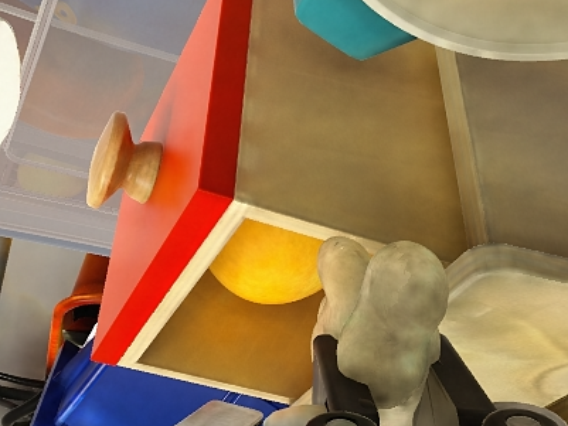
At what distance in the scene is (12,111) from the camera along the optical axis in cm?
30.1

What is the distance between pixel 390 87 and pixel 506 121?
35mm

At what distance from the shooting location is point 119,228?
11.73 inches

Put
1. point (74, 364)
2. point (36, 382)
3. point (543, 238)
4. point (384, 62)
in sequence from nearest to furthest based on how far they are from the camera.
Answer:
point (543, 238), point (384, 62), point (74, 364), point (36, 382)

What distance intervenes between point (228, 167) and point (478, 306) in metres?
0.073

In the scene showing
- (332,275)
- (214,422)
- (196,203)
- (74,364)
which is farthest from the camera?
(74,364)

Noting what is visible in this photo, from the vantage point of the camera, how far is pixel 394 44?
0.687 feet

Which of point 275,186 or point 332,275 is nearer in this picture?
point 332,275

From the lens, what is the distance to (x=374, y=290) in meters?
0.141

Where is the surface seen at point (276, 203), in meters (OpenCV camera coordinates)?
(-0.002, -0.002, 0.200)

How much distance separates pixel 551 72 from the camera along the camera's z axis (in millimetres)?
260

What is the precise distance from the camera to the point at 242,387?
0.952 ft

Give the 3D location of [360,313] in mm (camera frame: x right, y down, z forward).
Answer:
(14, 18, 147)

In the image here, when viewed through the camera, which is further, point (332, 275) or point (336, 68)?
point (336, 68)

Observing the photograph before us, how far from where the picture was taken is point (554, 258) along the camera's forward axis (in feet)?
0.667

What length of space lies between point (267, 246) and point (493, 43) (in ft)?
0.320

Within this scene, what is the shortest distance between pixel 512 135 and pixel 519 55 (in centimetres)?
3.5

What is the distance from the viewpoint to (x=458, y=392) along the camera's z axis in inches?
5.54

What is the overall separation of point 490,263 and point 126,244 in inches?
5.01

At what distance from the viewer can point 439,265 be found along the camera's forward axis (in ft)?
0.448

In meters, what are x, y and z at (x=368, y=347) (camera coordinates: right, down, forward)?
(0.015, 0.024, 0.144)

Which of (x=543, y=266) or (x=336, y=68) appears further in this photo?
(x=336, y=68)
